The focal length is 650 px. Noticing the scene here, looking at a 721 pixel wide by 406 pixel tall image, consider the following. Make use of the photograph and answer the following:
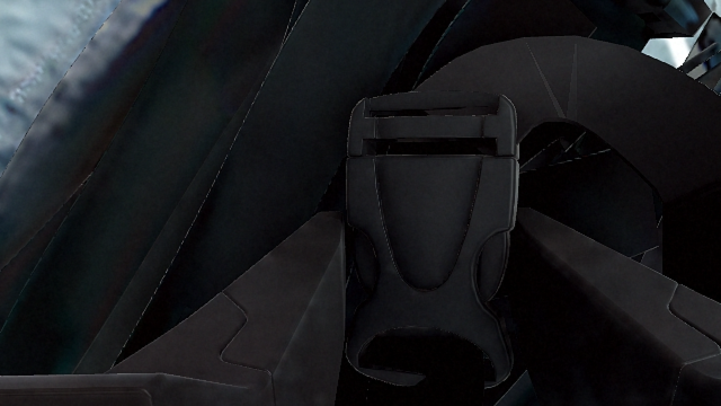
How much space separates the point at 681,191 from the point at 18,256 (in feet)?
0.42

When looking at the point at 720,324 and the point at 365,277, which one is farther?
the point at 365,277

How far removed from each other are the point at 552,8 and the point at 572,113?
33 mm

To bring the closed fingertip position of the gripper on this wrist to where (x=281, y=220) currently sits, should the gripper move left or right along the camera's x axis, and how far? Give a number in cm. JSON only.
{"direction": "left", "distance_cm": 2.3}

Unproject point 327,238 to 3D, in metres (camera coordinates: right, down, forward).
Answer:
(-0.005, 0.005, 0.092)

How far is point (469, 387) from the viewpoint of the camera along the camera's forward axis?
9.2 centimetres

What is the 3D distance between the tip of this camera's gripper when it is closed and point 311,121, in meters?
0.03

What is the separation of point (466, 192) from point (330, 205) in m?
0.04

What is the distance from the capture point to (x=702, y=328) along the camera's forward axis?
2.48 inches

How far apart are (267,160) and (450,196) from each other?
0.04m

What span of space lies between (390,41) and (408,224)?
36mm

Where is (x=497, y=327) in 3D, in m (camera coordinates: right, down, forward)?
(0.020, 0.018, 0.093)

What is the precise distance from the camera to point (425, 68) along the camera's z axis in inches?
4.35

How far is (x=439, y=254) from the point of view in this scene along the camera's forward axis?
0.309 ft

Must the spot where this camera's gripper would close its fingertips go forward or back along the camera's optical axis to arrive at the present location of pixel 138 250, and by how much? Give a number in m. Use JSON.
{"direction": "forward", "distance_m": 0.027}

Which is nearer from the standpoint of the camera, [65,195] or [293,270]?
[293,270]

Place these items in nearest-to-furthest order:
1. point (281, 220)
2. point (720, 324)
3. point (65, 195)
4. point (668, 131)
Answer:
point (720, 324), point (668, 131), point (281, 220), point (65, 195)

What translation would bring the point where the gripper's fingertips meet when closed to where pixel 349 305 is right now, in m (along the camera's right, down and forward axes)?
(-0.011, 0.012, 0.009)

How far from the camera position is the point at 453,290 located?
9.3 centimetres

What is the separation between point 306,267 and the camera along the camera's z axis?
8.1cm

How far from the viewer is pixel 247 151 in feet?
0.37

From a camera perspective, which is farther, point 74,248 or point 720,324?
point 74,248

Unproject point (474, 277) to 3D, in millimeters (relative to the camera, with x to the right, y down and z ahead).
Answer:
(16, 11, 93)

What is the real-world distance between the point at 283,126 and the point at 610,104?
0.05 metres

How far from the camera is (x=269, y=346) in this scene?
6.2 cm

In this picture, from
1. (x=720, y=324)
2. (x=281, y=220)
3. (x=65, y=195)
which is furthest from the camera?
(x=65, y=195)

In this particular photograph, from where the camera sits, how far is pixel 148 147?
13.2cm
